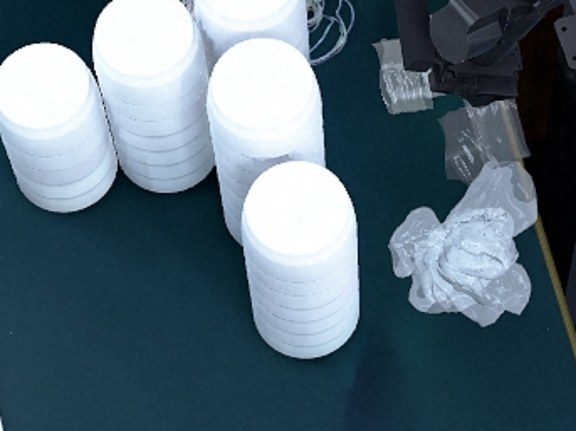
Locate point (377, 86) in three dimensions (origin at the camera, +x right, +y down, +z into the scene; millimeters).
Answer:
(103, -149, 2503)

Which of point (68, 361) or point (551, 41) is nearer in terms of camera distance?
point (68, 361)

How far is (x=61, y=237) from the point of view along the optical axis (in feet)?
8.01

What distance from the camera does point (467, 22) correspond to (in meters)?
2.15

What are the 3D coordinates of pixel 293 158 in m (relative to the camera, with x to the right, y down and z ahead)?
(0.005, -0.058, 2.212)

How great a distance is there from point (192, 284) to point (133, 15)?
0.33 metres

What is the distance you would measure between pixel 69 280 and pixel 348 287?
345mm

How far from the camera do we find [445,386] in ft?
7.70

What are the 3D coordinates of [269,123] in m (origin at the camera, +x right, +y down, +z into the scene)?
(-0.018, -0.091, 2.146)

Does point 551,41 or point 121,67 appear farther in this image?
point 551,41

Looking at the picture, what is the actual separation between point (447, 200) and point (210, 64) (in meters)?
0.32

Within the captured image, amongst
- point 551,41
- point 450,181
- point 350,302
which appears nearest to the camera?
point 350,302

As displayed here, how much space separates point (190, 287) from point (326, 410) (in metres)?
0.21

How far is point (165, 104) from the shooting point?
2.27m

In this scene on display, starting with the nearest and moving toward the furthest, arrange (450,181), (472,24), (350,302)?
(472,24) < (350,302) < (450,181)

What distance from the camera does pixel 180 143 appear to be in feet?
7.73

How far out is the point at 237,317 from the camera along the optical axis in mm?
2391

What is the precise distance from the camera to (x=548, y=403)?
2335 millimetres

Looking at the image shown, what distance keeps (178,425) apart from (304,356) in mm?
156

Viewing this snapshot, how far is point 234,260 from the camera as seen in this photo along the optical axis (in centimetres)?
242.0

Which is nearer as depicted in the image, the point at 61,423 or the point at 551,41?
the point at 61,423

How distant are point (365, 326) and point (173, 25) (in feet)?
1.32

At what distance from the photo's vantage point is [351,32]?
2.53 m
